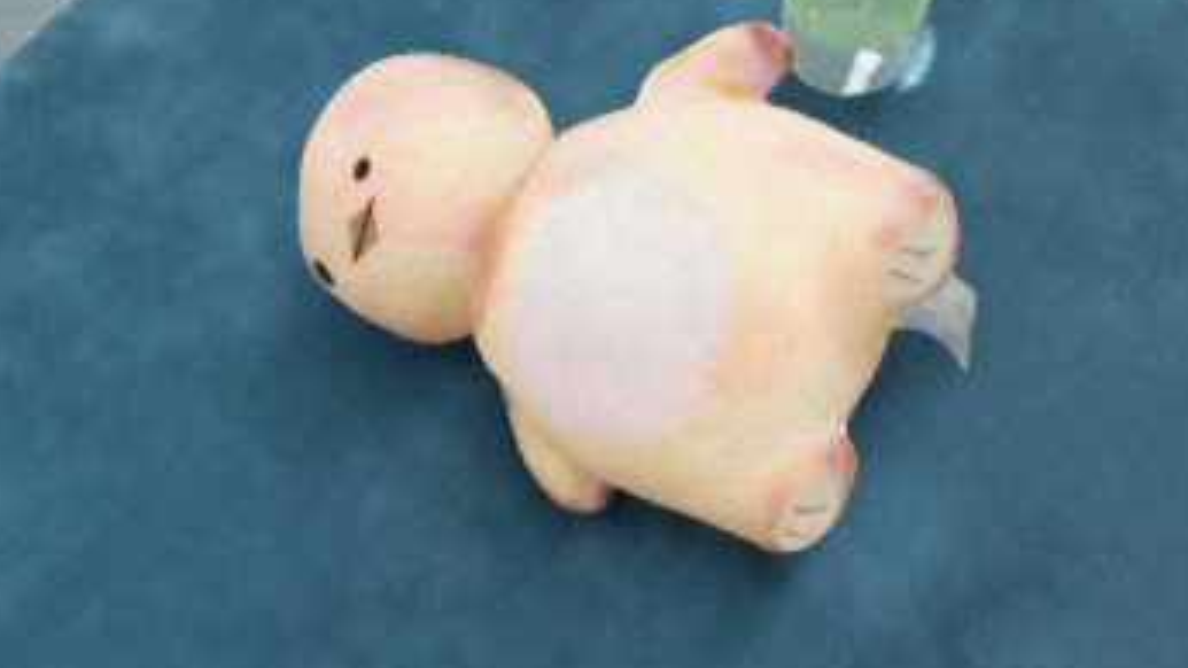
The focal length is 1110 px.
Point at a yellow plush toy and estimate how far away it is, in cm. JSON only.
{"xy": [745, 315], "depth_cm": 29.3}
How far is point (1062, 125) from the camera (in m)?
0.430
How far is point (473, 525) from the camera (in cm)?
38.7
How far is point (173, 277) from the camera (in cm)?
43.1
